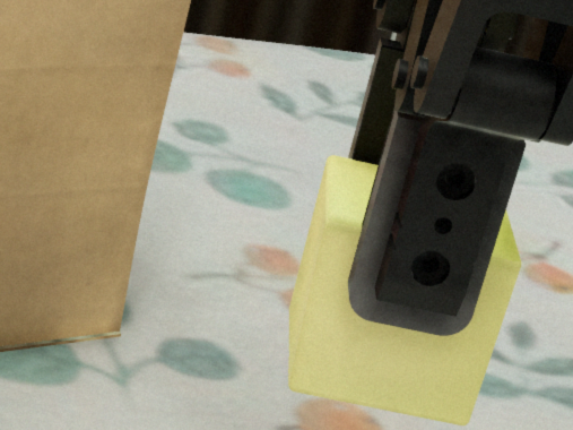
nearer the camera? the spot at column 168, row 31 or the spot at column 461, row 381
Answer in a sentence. Of the spot at column 168, row 31 and the spot at column 461, row 381, nearest the camera position is the spot at column 461, row 381.
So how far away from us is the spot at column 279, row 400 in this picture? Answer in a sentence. The spot at column 279, row 400 is at a depth of 43.2 centimetres.
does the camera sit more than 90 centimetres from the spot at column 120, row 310 no
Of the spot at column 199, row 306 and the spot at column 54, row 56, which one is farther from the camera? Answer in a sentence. Measured from the camera, the farther of the spot at column 54, row 56 and the spot at column 199, row 306 is the spot at column 199, row 306.
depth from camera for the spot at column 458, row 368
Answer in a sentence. The z-distance from the camera to the spot at column 458, row 368 is 30.4 centimetres.
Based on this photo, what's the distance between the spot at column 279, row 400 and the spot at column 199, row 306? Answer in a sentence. The segment joining the spot at column 279, row 400 and the spot at column 199, row 306 has a length of 5.1 centimetres.
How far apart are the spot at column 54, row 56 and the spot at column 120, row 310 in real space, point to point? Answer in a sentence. The real-world distance between the spot at column 54, row 56 and the spot at column 120, row 310 is approximately 8.0 centimetres.
